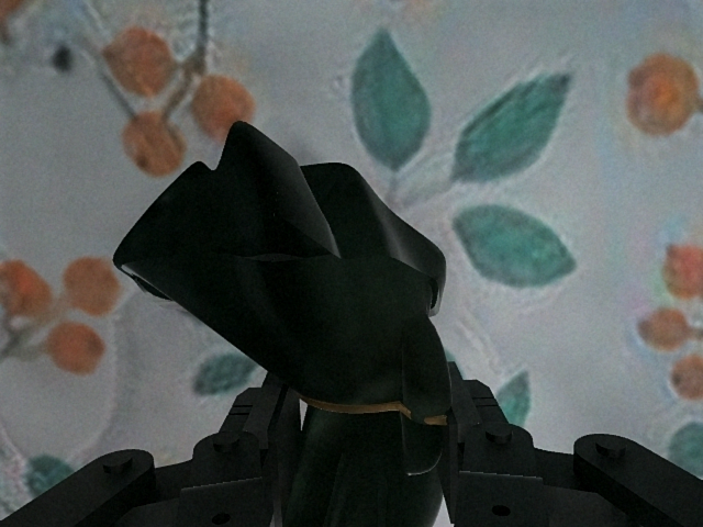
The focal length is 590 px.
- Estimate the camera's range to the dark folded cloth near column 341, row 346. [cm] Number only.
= 12.6
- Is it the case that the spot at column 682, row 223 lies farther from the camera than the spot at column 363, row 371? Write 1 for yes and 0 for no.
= 1
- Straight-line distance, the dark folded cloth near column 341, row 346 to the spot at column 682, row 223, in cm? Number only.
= 14.9
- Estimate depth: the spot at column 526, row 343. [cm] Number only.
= 22.0
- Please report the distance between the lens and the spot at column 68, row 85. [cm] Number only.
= 20.0
